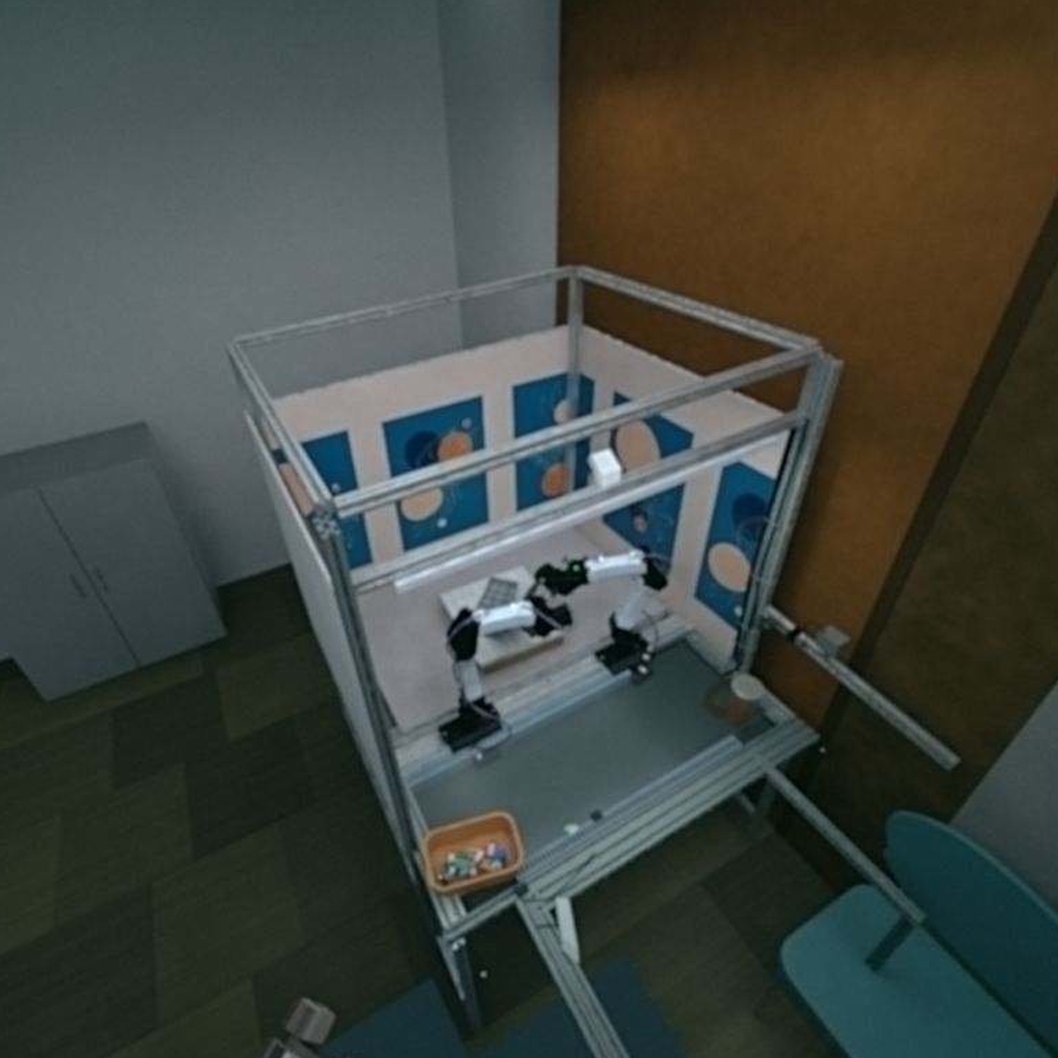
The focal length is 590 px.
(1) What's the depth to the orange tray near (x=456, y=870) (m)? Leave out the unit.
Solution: 1.55
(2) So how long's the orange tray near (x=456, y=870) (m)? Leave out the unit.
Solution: 0.25
